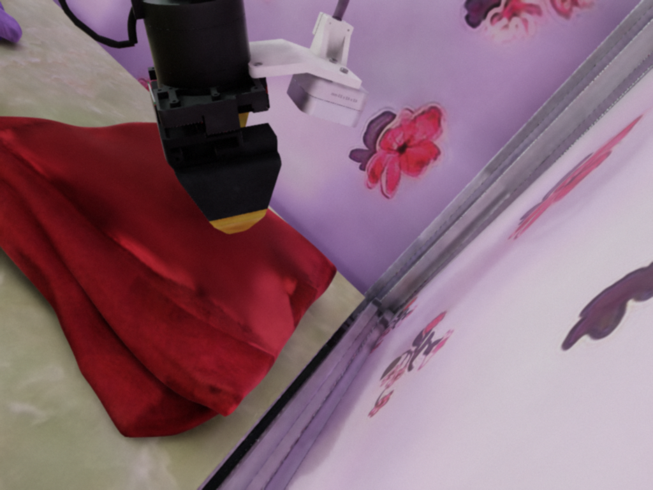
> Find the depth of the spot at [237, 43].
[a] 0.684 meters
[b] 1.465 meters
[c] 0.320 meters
c
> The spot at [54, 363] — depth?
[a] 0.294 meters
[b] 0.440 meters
a
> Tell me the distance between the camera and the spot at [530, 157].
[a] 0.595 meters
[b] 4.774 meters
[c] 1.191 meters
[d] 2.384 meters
a
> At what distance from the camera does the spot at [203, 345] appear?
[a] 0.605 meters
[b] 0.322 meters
b
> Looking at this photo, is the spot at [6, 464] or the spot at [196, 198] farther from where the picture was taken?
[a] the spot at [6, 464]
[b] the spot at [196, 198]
b
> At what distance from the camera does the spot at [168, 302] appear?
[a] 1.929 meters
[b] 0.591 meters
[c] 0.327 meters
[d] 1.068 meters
c
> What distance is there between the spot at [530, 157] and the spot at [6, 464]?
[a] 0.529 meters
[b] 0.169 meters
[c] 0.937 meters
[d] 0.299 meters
a
